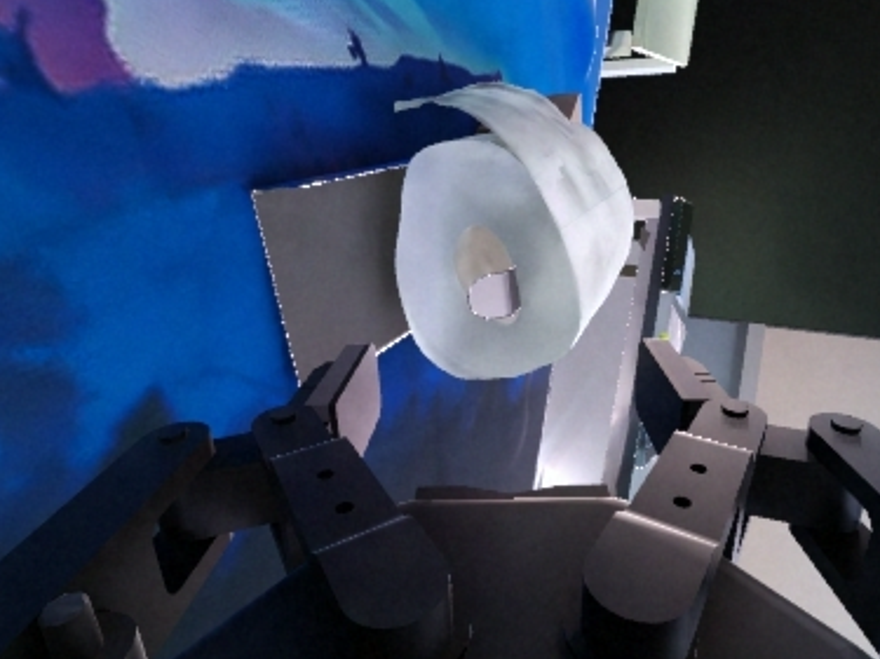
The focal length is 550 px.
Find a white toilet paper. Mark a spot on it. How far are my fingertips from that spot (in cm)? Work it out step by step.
Where the fingertips would meet: at (507, 372), depth ≈ 15.5 cm
White toilet paper: at (519, 172), depth ≈ 22.4 cm
Forward = object depth − fingertip depth = 22.4 − 15.5 = 6.9 cm
Right of the fingertips ≈ 0.5 cm
Down from the fingertips ≈ -7.4 cm
Total distance = √(forward² + right² + down²) = √(6.9² + 0.5² + (-7.4)²) = 10.1 cm
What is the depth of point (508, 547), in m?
0.076
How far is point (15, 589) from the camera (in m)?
0.069
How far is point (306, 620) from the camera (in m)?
0.065
